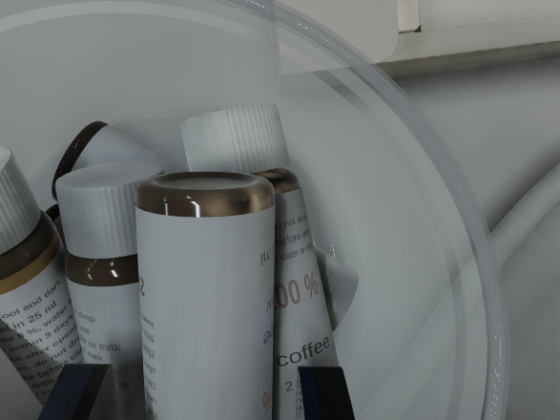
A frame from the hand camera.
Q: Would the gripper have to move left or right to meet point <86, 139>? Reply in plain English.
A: To reach point <86, 139>, the hand has to go left.
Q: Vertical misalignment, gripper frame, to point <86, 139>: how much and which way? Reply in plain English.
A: Looking through the wrist camera, the vertical separation between the gripper's forward line and point <86, 139> is 3.4 centimeters up.
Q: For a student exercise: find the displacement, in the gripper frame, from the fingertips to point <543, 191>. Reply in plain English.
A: To land the fingertips on point <543, 191>, translate the gripper 7.7 centimeters to the right, 2.2 centimeters up and 5.0 centimeters forward.
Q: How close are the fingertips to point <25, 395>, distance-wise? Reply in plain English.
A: The straight-line distance between the gripper tips and point <25, 395> is 3.5 centimeters.
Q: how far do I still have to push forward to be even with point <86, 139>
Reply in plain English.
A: The forward offset of point <86, 139> from the gripper's fingertips along the tool axis is 5.2 centimeters.
